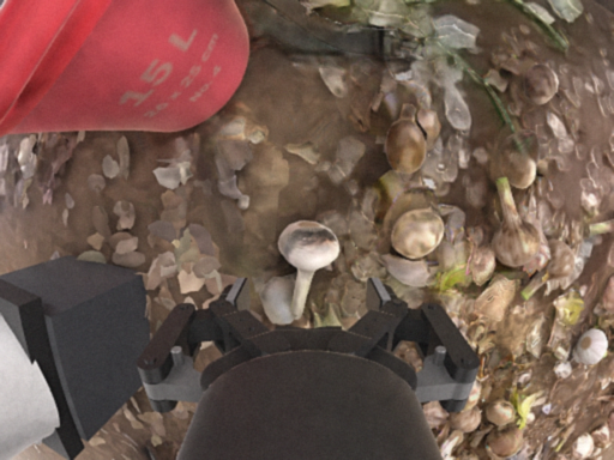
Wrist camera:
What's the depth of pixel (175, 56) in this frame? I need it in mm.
About 161 millimeters
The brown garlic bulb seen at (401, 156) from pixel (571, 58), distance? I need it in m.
About 0.296 meters
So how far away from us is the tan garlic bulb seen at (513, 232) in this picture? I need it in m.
About 0.242 meters
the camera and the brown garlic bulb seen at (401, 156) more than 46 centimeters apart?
No
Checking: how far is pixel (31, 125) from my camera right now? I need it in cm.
About 11.8 centimeters
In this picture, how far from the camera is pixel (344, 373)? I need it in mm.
About 69 millimeters
